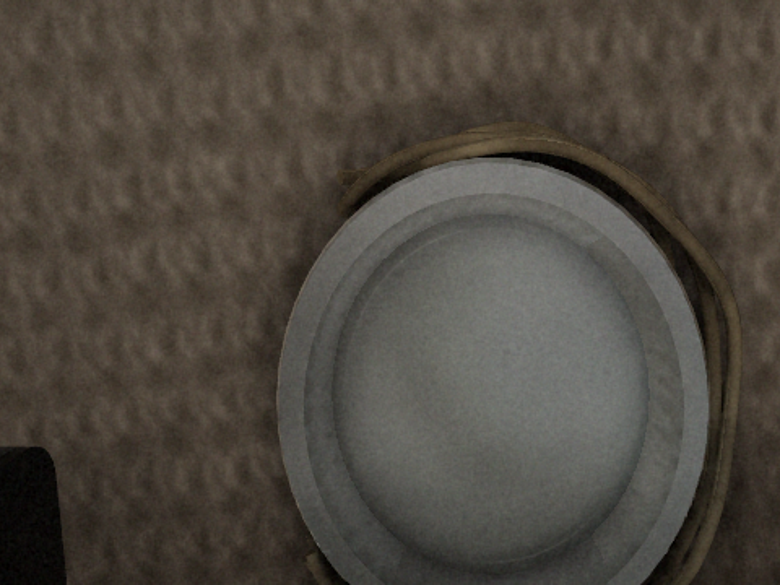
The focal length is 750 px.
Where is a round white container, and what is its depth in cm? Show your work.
Pixel: (429, 316)
Edges: (281, 352), (742, 352)
Size in pixels = 742 - 281 = 461 px
Real size ≈ 6.5 cm
Distance from the camera = focal length * real size / size in pixels = 750 * 6.5 / 461 = 10.6 cm
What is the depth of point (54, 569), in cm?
8.2
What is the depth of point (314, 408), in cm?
10.9
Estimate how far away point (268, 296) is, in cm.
11.6
